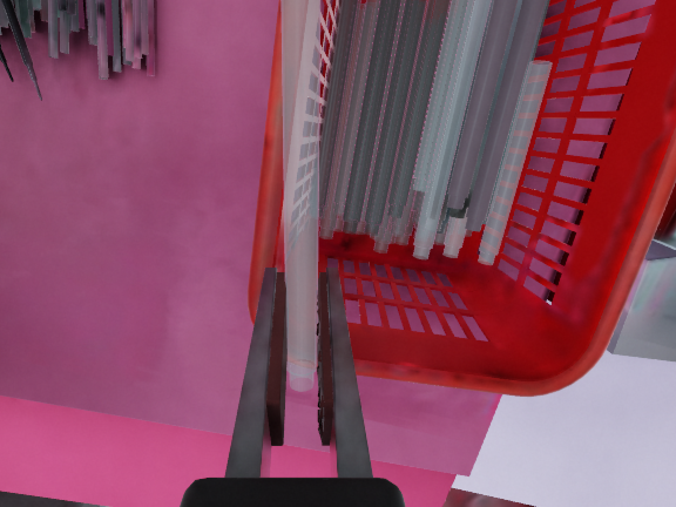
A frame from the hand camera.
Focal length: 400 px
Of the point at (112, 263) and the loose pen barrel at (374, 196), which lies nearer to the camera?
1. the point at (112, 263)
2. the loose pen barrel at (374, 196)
2. the loose pen barrel at (374, 196)
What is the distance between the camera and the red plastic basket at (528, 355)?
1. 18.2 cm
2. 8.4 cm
1. 18.2 cm
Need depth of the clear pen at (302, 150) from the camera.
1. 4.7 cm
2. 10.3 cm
2. 10.3 cm
